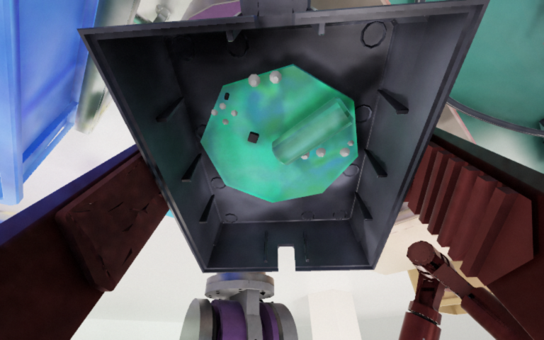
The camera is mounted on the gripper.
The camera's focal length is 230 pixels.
Determine whether point [321, 163] is positioned at a distance of less than 4 centimeters from the camera.
No
Is point [43, 44] nearer than 40 centimeters to the camera or not?
Yes
Less than 20 centimeters between the lens and point [355, 120]?
Yes
Tell me if the black cord @ [482, 117] is farther away than point [498, 15].
Yes
closer one? point [248, 231] / point [33, 113]
Answer in a sentence.
Of point [248, 231] and point [33, 113], the one in front from the camera's view is point [248, 231].
What depth would a depth sensor at the camera report for point [73, 121]? Round it. Answer in a sentence.
Measured from the camera, point [73, 121] is 41 centimeters away.
Estimate, in the real 3D scene, the distance from the black cord @ [482, 117] to point [33, 113]. Round it. Answer in a sentence.
From the black cord @ [482, 117] to point [33, 113] it is 48 centimeters.
